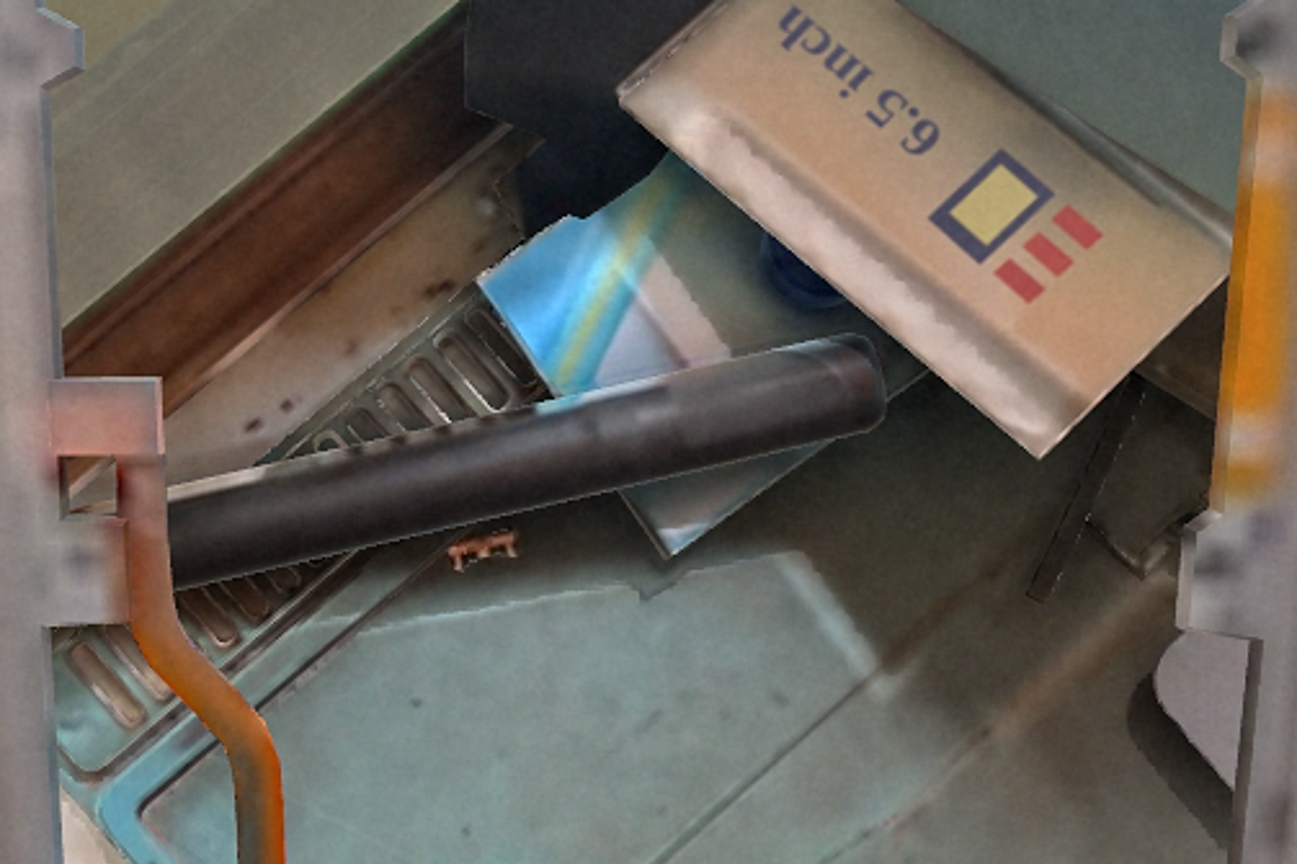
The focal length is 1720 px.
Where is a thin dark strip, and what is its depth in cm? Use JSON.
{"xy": [1048, 568], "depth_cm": 27.7}
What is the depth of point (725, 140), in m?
0.262
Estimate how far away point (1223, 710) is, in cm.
27.3
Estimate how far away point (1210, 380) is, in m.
0.273
